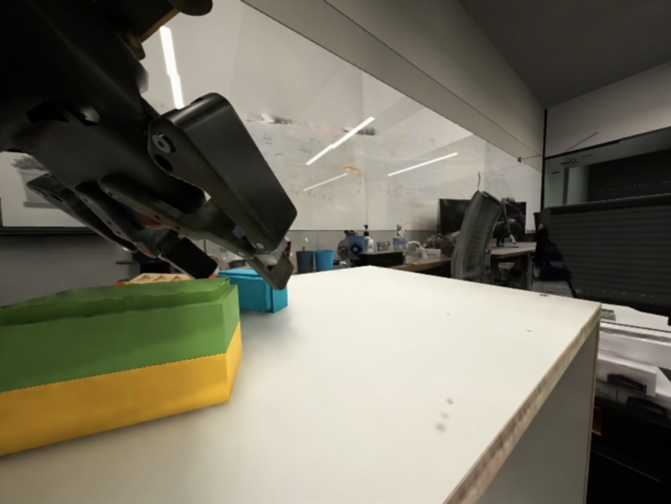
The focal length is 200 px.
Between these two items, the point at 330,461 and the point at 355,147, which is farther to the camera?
the point at 355,147

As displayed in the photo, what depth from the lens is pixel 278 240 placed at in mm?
93

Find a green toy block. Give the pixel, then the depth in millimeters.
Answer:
[77,319], 62 millimeters

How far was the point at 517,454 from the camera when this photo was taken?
0.22 m

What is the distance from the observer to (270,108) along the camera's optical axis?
1162 millimetres

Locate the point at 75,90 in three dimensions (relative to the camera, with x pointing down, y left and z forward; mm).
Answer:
(-50, 81, 62)

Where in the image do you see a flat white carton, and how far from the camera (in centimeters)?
(616, 370), 43.1 centimeters

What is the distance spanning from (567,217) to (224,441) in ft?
4.54

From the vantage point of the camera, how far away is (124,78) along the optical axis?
72 millimetres

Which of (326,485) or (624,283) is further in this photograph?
(624,283)

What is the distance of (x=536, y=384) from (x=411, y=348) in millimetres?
49

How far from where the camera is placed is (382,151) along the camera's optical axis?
166.5cm

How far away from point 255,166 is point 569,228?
1.35 metres

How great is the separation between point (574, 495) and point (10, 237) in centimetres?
148.3

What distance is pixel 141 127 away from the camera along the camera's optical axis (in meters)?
0.08

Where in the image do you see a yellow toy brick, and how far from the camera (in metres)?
(121, 408), 0.066 metres

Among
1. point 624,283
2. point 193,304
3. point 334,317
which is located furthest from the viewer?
point 624,283

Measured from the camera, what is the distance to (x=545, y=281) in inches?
38.51

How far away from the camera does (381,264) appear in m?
0.86

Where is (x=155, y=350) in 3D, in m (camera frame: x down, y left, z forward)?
(0.034, 0.061, 0.068)
